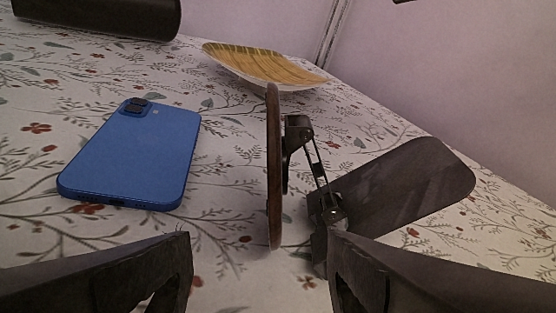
Does the spot at 64,129 lie left or right of the jaws? Answer: left
Is the phone seen at 151,142 beyond where the jaws end up after a 30 cm advance along their pointing direction? Yes or no? Answer: No
Does the ray from the fingers go within 3.6 cm of the spot at 304,146? Yes or no? Answer: Yes
Report the distance the phone stand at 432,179 lies ahead of the fingertips along the gripper's heading. Answer in centimetres. Round it. Leave out the unit. Answer: 8
What's the left-right and up-down distance between where the gripper is pointing and the phone seen at 151,142 in centimetres? Round it. Leave out the unit. Count right and up as positive. Answer: [-9, 0]
left shift needed to align gripper with the phone stand? Yes or no? Answer: No
i need the depth for the spot at 64,129
Answer in centimetres. Round it. Leave out the unit. Answer: 23
Compared with the jaws, is the spot at 488,209 on the left or the right? Answer: right
